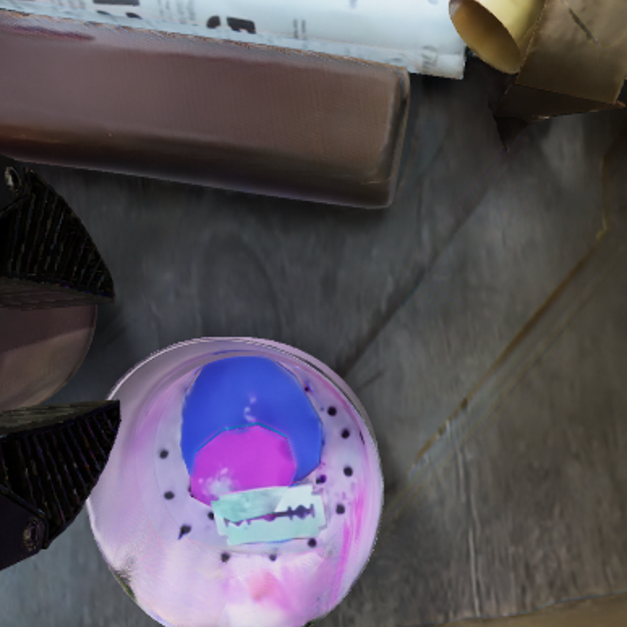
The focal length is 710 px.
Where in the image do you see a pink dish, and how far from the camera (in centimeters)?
[149,561], 26.7 centimeters

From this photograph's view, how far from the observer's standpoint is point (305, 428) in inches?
10.72

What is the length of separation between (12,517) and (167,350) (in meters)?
0.111

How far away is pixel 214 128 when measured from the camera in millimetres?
228

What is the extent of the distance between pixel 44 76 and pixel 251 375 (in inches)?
4.94

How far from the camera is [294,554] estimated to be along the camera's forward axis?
10.98 inches

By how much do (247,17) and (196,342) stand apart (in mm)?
109

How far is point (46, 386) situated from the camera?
269 millimetres

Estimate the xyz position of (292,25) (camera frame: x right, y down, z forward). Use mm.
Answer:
(-7, -94, 230)

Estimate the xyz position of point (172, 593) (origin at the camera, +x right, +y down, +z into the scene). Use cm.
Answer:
(-5.0, 10.1, 26.2)

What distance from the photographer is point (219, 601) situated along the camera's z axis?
0.266 metres

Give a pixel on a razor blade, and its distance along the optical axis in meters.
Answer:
(271, 509), 0.277 meters

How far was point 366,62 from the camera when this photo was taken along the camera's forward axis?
0.720ft

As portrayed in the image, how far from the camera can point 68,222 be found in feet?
0.560

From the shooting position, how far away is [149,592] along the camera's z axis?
0.258m
